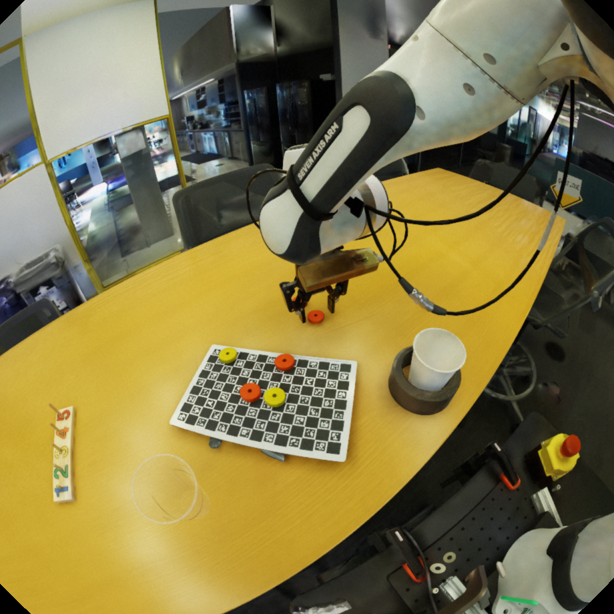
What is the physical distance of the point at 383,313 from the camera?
624mm

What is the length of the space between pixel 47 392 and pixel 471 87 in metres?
0.90

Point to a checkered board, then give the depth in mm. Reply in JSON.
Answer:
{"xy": [211, 414], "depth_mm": 440}

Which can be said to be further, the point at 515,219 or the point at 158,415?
the point at 515,219

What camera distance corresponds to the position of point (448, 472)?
1.16m

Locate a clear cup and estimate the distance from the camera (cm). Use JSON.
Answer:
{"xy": [183, 498], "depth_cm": 34.0}

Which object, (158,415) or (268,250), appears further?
(268,250)

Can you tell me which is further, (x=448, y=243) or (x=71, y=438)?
(x=448, y=243)

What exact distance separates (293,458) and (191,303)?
466mm

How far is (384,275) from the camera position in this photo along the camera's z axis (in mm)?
727

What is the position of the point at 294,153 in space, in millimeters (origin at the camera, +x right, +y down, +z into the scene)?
(-17, -216, 362)

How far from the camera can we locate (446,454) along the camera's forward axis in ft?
4.04

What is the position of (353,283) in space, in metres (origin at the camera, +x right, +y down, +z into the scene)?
(0.117, -0.058, 0.708)

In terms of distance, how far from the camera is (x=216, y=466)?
38.5 centimetres

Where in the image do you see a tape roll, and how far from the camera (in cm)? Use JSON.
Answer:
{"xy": [400, 392], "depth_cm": 43.3}

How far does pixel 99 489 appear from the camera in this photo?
330mm

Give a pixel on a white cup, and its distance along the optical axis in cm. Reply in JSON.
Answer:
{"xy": [436, 363], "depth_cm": 46.9}

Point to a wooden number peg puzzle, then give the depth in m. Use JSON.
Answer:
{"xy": [65, 424], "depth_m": 0.406}

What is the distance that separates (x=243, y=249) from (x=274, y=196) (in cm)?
60.5

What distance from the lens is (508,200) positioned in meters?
1.20

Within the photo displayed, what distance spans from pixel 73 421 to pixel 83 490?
0.520ft

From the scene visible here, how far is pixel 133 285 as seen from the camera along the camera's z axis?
2.538 feet
